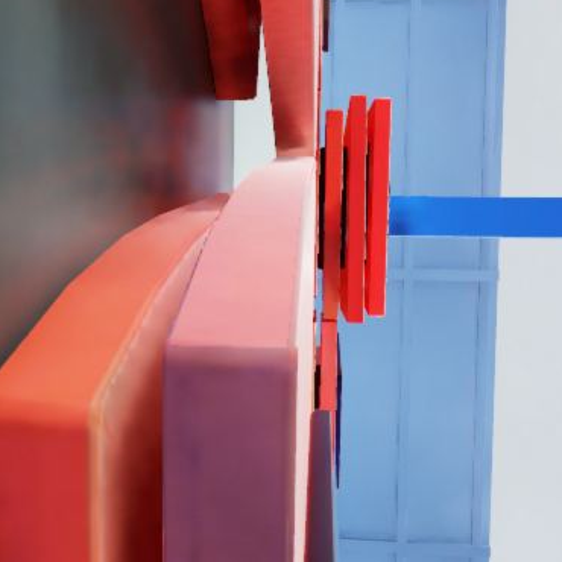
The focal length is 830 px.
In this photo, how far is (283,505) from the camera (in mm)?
125

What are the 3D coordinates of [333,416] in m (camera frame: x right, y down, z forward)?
(0.067, 0.176, 1.081)

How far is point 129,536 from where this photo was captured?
0.15 meters

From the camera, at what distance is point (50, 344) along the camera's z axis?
0.474 feet

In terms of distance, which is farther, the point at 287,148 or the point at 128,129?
the point at 287,148

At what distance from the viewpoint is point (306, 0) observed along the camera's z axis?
1.014 feet

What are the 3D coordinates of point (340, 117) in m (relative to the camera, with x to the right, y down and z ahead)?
(0.072, -0.199, 1.030)

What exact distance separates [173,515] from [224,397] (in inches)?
0.80

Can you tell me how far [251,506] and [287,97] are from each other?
278 mm

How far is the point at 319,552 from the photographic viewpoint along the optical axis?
9.85 inches

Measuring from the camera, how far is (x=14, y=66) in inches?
5.70

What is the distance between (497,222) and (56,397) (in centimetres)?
167.8

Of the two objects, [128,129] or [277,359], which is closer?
[277,359]

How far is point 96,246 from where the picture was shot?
20.1 centimetres

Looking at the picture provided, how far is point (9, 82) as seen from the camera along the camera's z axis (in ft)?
0.47

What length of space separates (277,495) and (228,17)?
0.28 meters

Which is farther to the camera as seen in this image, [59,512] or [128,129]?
[128,129]
